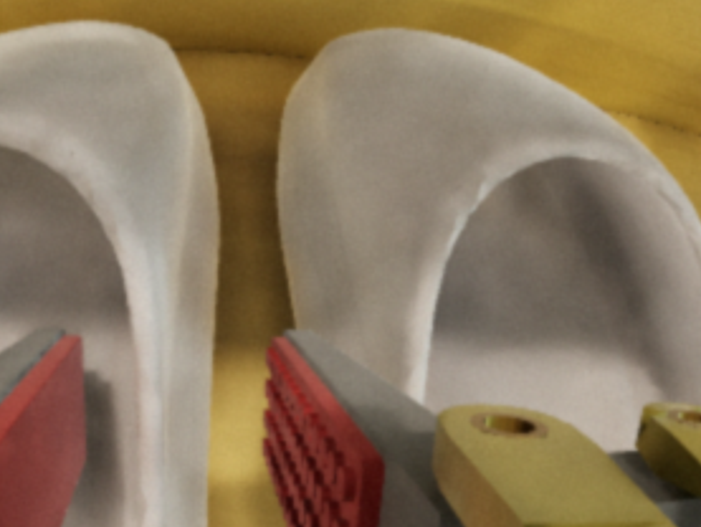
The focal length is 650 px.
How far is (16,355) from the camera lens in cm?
7.6

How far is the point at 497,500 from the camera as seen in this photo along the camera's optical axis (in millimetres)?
33

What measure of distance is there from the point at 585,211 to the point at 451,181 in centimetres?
10.5

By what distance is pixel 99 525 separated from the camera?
0.103m

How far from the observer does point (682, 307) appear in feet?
0.487

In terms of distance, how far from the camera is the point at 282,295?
6.82 inches

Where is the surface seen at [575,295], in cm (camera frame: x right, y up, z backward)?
(6.2, -0.7, -17.3)

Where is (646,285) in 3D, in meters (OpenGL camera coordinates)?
(0.082, -0.003, -0.169)

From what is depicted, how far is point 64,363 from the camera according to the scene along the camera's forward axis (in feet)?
0.266

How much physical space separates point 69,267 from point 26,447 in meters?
0.094

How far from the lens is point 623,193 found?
0.179 metres

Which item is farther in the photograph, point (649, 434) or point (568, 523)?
point (649, 434)

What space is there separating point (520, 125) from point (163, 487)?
8.6 cm

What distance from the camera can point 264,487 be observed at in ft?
0.456

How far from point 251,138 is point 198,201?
0.062 meters

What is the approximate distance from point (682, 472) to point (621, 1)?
0.236 m

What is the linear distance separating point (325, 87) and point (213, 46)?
3.49 inches

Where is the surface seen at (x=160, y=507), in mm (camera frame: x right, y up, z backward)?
(-30, -39, -95)

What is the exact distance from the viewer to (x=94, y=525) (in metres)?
0.103
